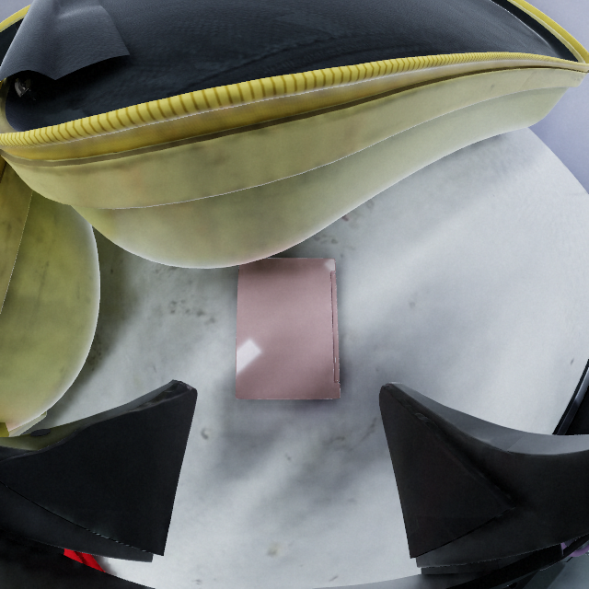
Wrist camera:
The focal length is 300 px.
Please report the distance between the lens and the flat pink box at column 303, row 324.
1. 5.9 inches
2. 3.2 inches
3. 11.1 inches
1. 5.9 inches
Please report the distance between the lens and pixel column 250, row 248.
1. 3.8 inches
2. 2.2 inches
1. 3.8 inches
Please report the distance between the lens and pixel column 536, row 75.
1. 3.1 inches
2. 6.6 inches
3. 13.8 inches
1. 3.1 inches
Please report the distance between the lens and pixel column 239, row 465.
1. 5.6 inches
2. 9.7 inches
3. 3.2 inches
1. 5.6 inches
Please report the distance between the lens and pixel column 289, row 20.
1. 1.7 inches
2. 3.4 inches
2. 3.4 inches
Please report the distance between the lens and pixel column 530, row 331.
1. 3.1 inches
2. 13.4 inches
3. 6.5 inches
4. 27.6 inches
3. 6.5 inches
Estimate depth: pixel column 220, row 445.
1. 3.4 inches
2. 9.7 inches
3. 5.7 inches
3. 5.7 inches
